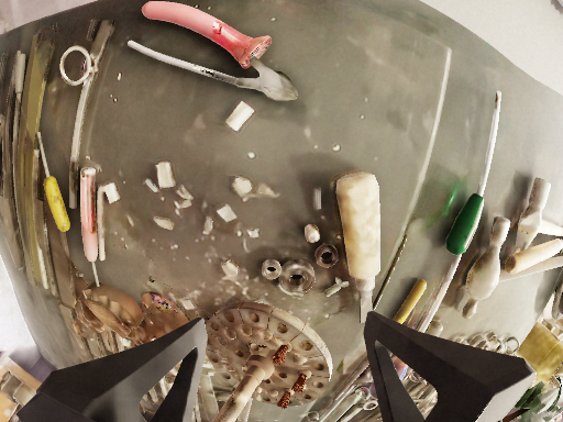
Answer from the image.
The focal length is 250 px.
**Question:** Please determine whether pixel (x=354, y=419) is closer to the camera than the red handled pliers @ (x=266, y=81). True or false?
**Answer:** false

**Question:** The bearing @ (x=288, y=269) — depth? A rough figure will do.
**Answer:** 21 cm

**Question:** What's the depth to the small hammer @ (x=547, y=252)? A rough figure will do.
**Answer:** 18 cm

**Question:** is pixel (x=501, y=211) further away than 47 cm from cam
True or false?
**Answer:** false

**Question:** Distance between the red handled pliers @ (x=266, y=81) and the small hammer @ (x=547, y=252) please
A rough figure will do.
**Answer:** 36 cm

